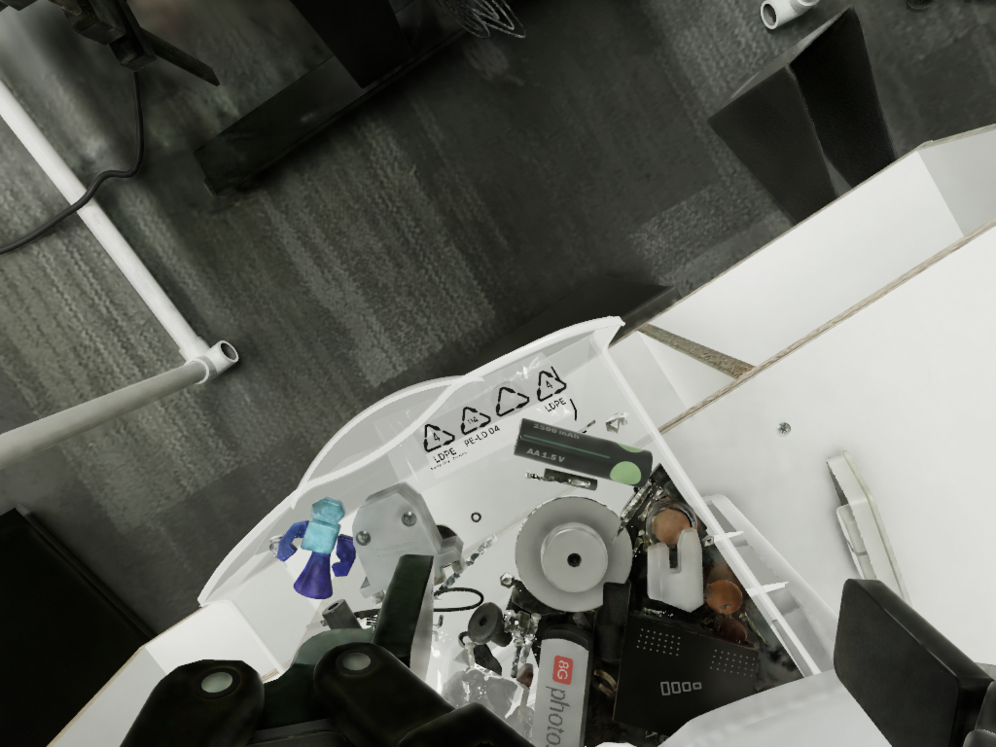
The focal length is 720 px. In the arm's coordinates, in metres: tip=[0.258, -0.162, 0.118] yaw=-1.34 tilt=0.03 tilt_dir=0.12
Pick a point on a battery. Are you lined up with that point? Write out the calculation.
Battery: at (592, 463)
Spot straight below the gripper: (580, 464)
Offset right in the image ≈ 0.004 m
Offset up in the image ≈ 0.001 m
Image right, in the arm's axes = (cos(yaw), sin(yaw)) = (cos(-1.34), sin(-1.34)) = (0.229, -0.973)
Image up, in the arm's axes = (-sin(yaw), cos(yaw)) = (0.973, 0.229)
Move = offset right · image right + offset up · image up = 0.004 · (0.229, -0.973) + 0.001 · (0.973, 0.229) = (0.002, -0.004) m
New position = tip + move = (0.258, -0.162) + (0.002, -0.004) = (0.260, -0.166) m
Distance to move = √(0.002² + (-0.004)²) = 0.004 m
Lined up (within 0.02 m)? 0.004 < 0.02, so yes
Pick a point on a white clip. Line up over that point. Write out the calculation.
White clip: at (680, 579)
Spot straight below the gripper: (580, 464)
Offset right in the image ≈ 0.037 m
Offset up in the image ≈ -0.039 m
Image right, in the arm's axes = (cos(yaw), sin(yaw)) = (cos(-1.34), sin(-1.34)) = (0.229, -0.973)
Image up, in the arm's axes = (-sin(yaw), cos(yaw)) = (0.973, 0.229)
Move = offset right · image right + offset up · image up = 0.037 · (0.229, -0.973) + (-0.039) · (0.973, 0.229) = (-0.029, -0.045) m
New position = tip + move = (0.258, -0.162) + (-0.029, -0.045) = (0.229, -0.207) m
Distance to move = √((-0.029)² + (-0.045)²) = 0.054 m
Lined up before moving (within 0.02 m)? 0.054 ≥ 0.02, so no
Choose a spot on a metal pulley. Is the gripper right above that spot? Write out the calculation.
Metal pulley: at (554, 544)
Spot straight below the gripper: (580, 464)
Offset right in the image ≈ -0.008 m
Offset up in the image ≈ -0.029 m
Image right, in the arm's axes = (cos(yaw), sin(yaw)) = (cos(-1.34), sin(-1.34)) = (0.229, -0.973)
Image up, in the arm's axes = (-sin(yaw), cos(yaw)) = (0.973, 0.229)
Move = offset right · image right + offset up · image up = -0.008 · (0.229, -0.973) + (-0.029) · (0.973, 0.229) = (-0.030, 0.001) m
New position = tip + move = (0.258, -0.162) + (-0.030, 0.001) = (0.228, -0.161) m
Distance to move = √((-0.030)² + 0.001²) = 0.030 m
Lined up (within 0.02 m)? 0.030 ≥ 0.02, so no
